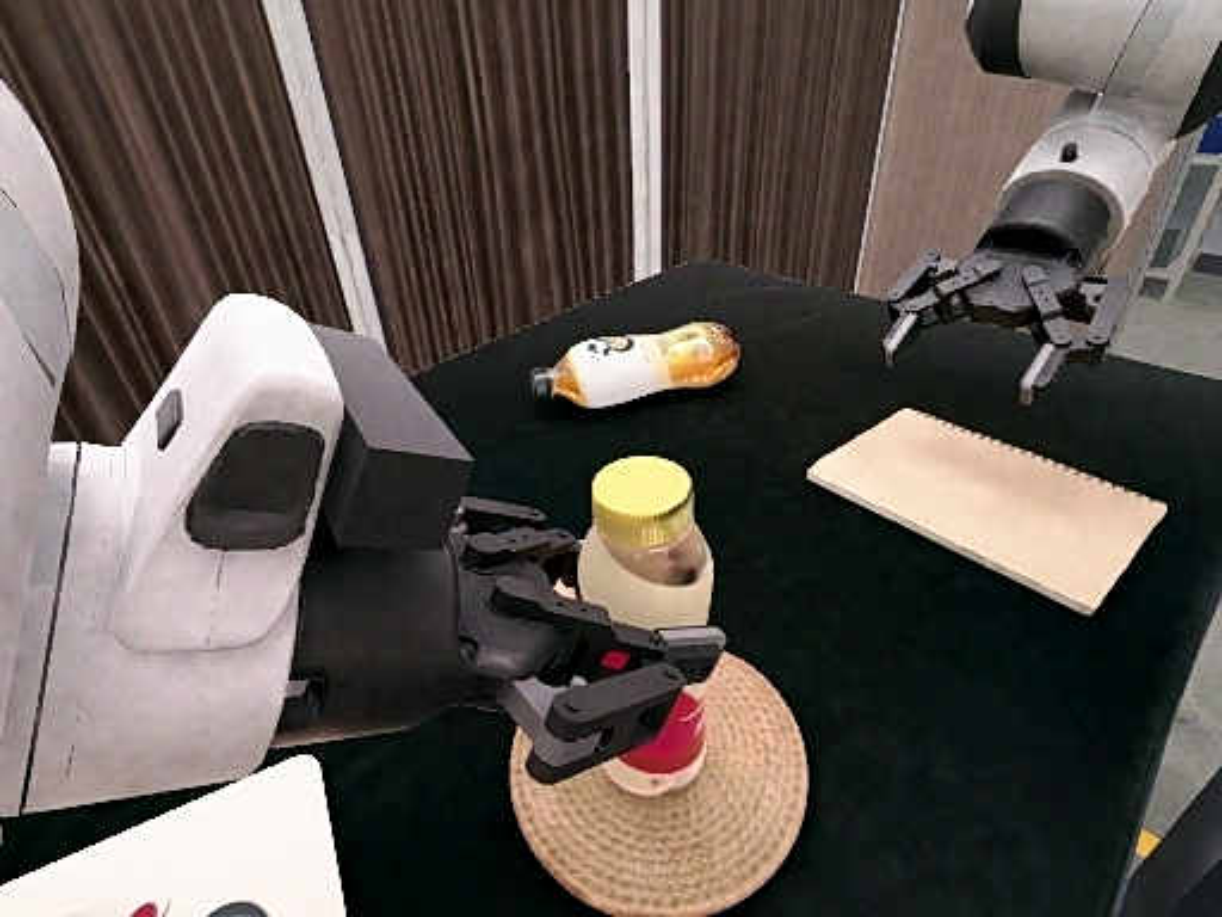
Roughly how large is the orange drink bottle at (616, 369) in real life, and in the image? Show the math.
Physical size ~ 19.8 cm
Opposite edges: (549, 381), (739, 349)
Size in pixels = sqrt((739 - 549)**2 + (381 - 349)**2) = 193 px
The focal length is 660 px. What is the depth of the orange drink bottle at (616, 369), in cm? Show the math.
Depth = focal length * physical size / size in pixels = 660 * 19.8 / 193 = 67.7 cm
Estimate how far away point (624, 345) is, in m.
0.656
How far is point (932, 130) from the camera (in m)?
1.304
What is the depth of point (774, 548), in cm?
49.9
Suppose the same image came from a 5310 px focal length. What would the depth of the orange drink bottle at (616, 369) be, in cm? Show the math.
Depth = focal length * physical size / size in pixels = 5310 * 19.8 / 193 = 544.8 cm
